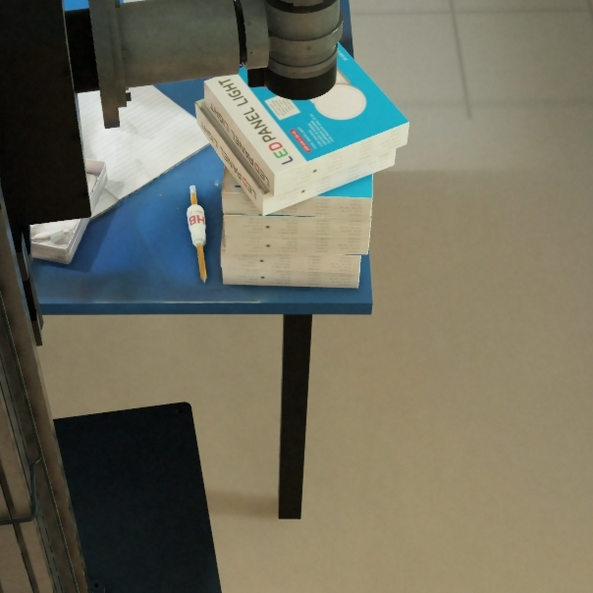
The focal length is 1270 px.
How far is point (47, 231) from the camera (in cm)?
170.7
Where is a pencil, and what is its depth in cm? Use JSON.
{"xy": [199, 220], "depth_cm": 170.0}
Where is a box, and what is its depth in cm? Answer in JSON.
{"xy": [307, 281], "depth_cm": 163.5}
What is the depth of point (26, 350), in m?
1.252
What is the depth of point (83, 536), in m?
1.880
